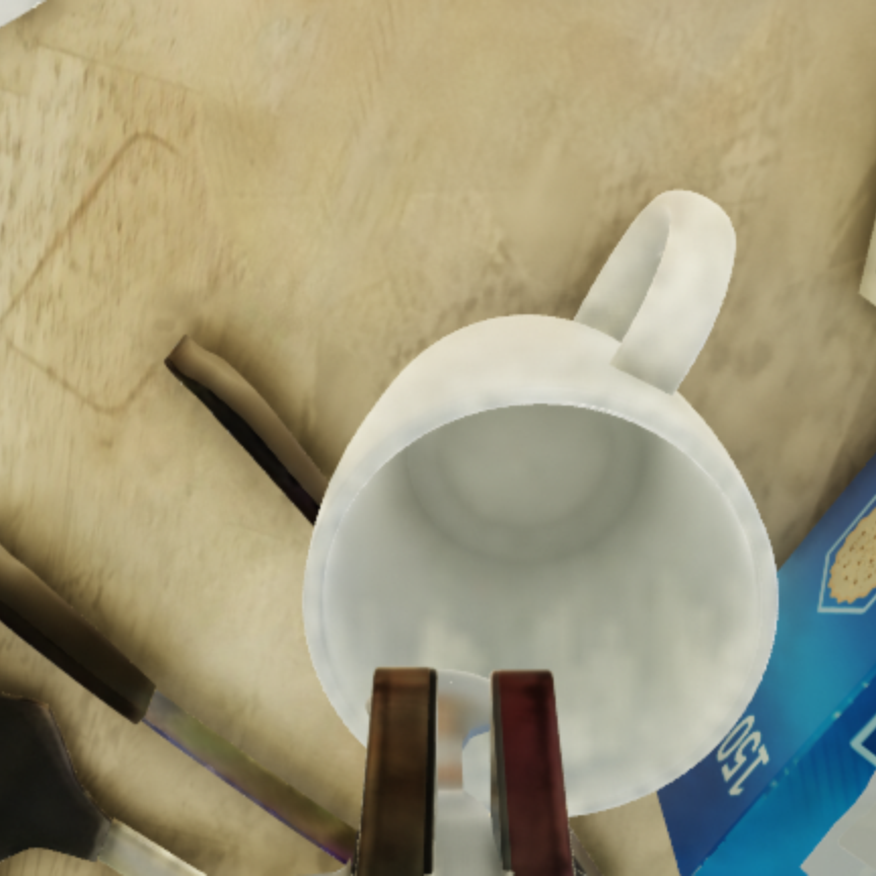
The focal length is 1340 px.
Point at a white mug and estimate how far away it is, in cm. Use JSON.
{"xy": [587, 471], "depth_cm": 36.8}
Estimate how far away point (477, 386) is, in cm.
25.7
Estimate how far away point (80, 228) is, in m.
0.356
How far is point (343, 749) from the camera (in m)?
0.404
